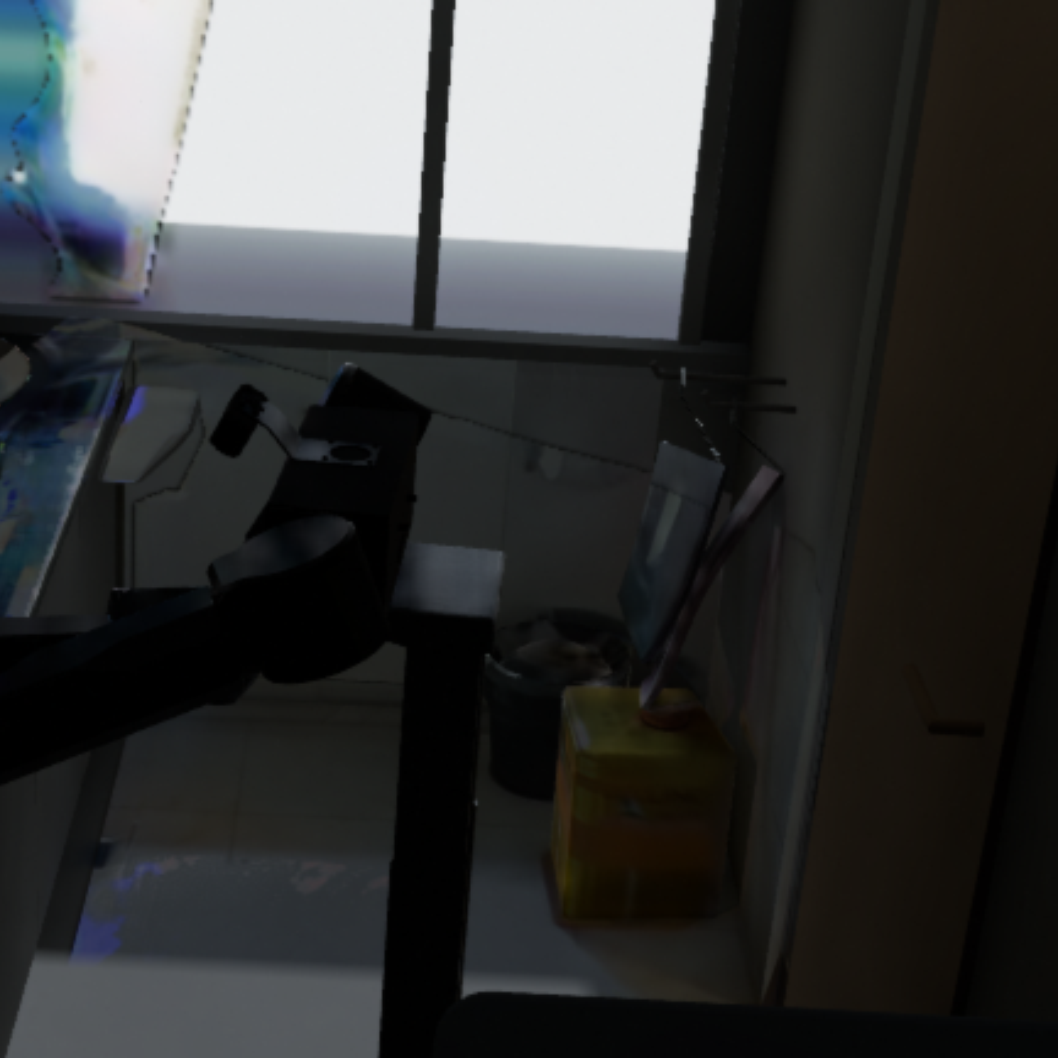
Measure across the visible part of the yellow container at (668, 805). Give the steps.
Real size: about 31.7 cm
Opposite edges: (553, 802), (732, 807)
Size in the image = sqrt((732 - 553)^2 + (807 - 802)^2) = 179 px
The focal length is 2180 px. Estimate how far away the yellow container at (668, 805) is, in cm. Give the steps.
Depth = focal length * real size / size in the image = 2180 * 31.7 / 179 = 386.1 cm
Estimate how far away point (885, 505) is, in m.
2.693
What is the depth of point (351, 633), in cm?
185.4
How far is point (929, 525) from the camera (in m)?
2.475
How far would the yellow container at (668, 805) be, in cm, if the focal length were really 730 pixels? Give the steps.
Depth = focal length * real size / size in the image = 730 * 31.7 / 179 = 129.3 cm
